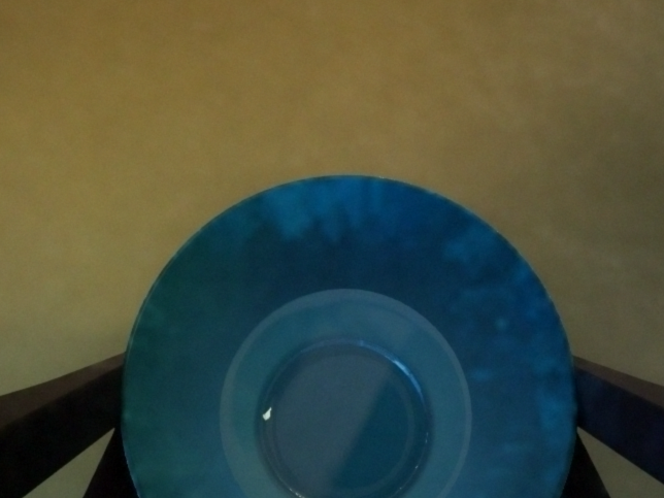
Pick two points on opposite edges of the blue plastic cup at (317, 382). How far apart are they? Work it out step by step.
True span ≈ 7.7 cm
Opposite edges: (121, 379), (577, 386)
Span in pixels = √((577 − 121)² + (386 − 379)²) = 456 px
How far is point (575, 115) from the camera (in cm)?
20.8
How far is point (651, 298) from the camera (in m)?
0.182
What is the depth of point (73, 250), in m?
0.191
